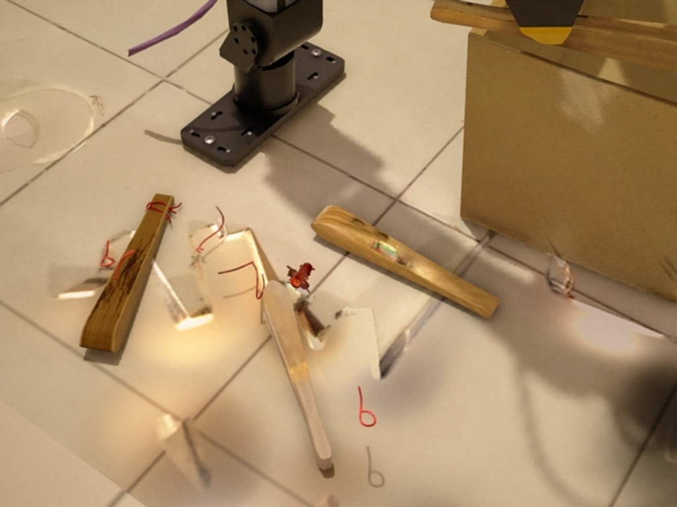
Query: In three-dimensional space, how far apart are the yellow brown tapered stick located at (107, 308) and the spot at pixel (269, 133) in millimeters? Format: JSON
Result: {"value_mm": 267}
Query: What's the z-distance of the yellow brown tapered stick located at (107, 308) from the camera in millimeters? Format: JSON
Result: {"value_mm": 783}
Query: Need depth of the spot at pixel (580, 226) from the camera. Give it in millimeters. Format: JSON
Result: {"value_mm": 821}
